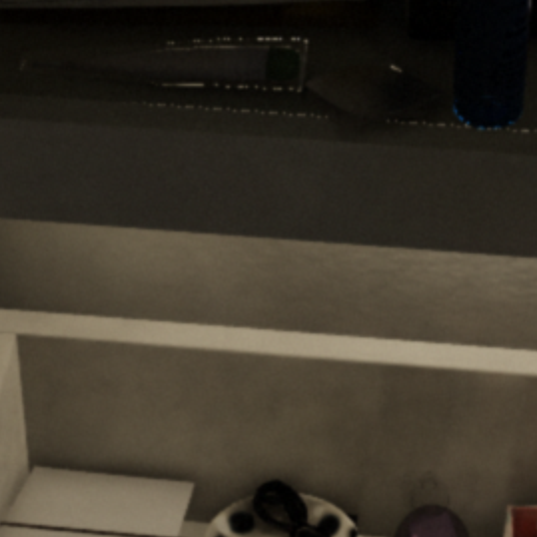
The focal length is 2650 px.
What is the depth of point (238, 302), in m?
1.637
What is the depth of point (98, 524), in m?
1.642
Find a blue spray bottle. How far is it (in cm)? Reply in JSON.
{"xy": [502, 72], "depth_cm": 114.8}
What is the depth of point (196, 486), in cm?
171.2
